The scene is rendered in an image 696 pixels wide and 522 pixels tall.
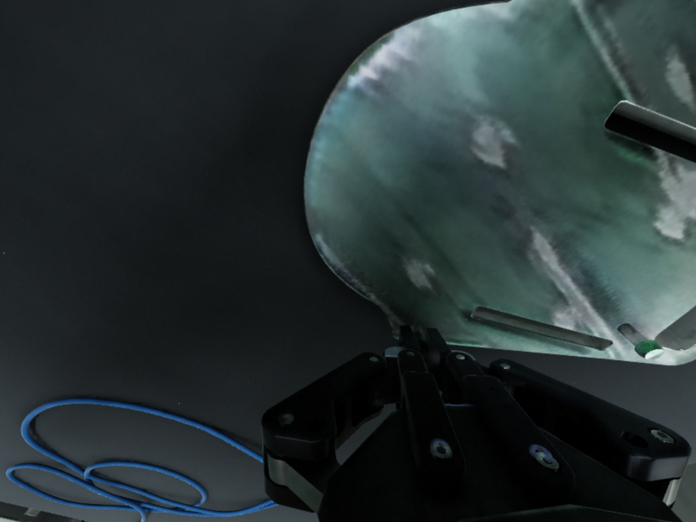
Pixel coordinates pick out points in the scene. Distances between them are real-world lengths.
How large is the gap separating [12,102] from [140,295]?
121 millimetres

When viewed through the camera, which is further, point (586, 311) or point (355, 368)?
point (586, 311)

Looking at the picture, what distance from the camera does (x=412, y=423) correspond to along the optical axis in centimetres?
7.0

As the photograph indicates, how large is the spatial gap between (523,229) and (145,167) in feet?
0.681

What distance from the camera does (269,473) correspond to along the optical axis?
7.6cm

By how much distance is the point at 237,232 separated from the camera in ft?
0.562

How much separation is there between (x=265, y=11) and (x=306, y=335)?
0.619 ft

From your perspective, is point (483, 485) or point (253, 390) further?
point (253, 390)

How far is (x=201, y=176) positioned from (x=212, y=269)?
63 millimetres

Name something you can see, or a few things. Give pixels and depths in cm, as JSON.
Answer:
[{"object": "pale board", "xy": [460, 220], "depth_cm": 12.9}, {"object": "blue cord", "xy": [90, 484], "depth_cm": 40.3}]

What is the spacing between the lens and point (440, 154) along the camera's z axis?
116 millimetres

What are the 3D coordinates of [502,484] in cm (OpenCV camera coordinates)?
(3.8, 5.6, 5.6)

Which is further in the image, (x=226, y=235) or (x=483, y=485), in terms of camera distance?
(x=226, y=235)

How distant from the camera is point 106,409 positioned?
0.997ft

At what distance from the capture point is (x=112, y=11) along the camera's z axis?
0.127m

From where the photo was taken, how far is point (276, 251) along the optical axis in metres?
0.175

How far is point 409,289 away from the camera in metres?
0.151

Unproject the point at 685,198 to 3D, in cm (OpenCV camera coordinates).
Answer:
(15.8, -2.8, 11.2)
